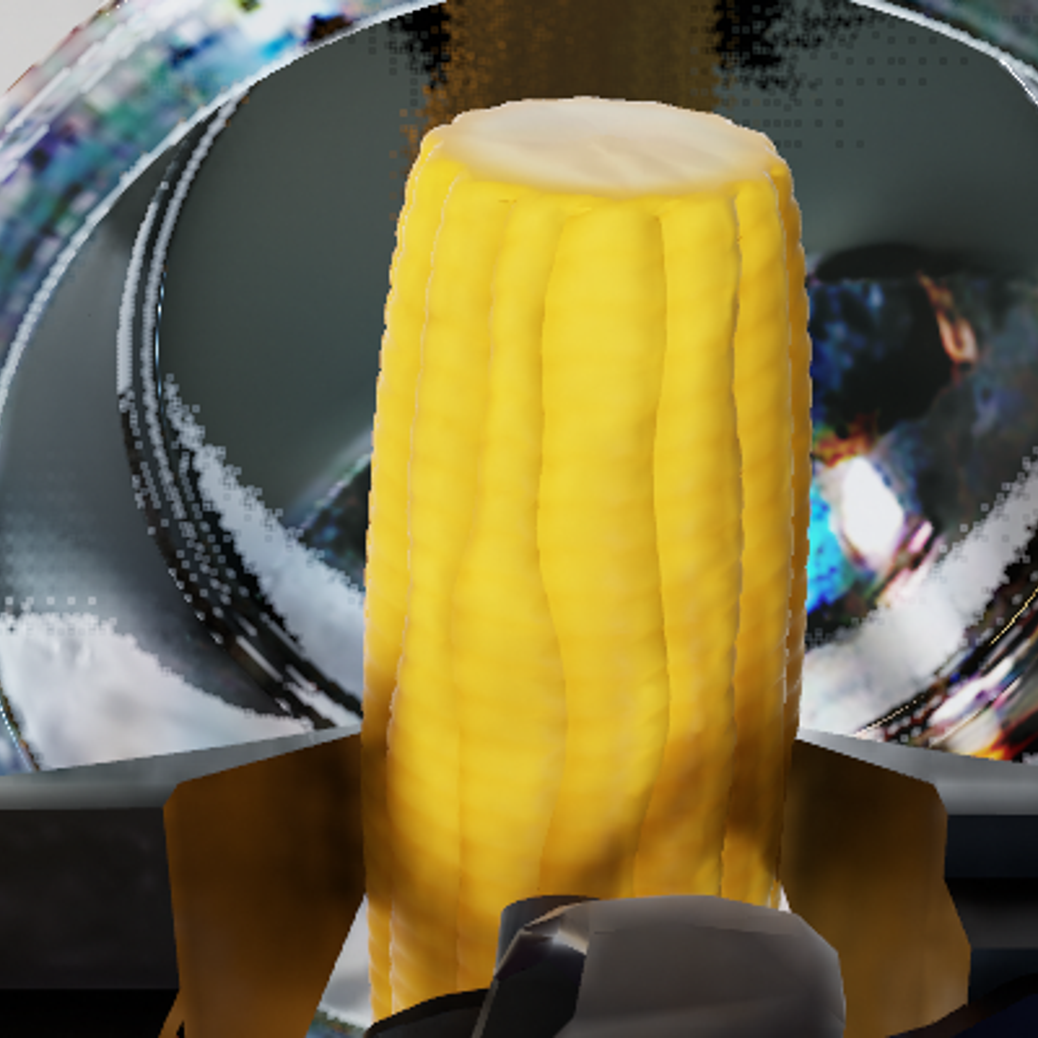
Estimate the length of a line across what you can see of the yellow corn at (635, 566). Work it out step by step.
Physical size ≈ 4.7 cm
Opposite edges: (368, 555), (806, 574)
Size in pixels = √((806 − 368)² + (574 − 555)²) = 438 px
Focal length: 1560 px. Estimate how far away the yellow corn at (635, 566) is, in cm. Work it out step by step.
Depth = focal length × physical size ÷ size in pixels = 1560 × 4.7 ÷ 438 = 16.7 cm
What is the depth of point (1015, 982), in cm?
12.3
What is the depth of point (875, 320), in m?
0.313
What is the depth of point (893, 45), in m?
0.281
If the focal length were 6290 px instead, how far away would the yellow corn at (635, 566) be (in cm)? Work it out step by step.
Depth = focal length × physical size ÷ size in pixels = 6290 × 4.7 ÷ 438 = 67.5 cm
